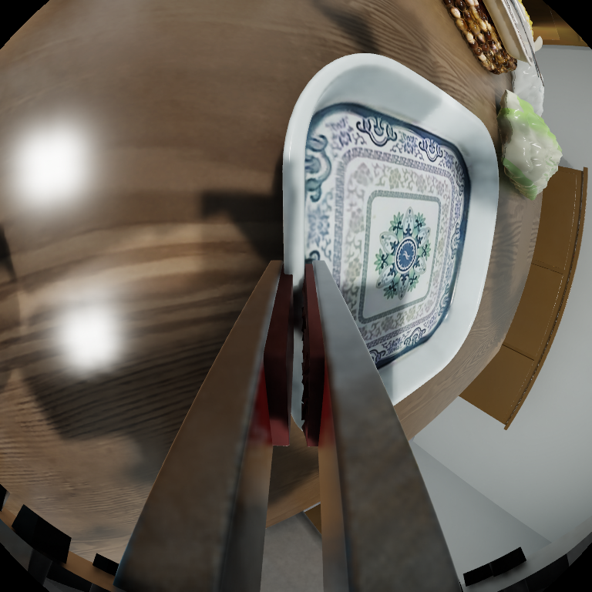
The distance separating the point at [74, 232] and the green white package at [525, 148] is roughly 34 centimeters.
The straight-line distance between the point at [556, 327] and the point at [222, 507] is 178 centimeters.
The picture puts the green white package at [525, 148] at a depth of 16 centimeters.
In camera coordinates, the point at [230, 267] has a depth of 10 centimeters.
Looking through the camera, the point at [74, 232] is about 6 centimeters away.
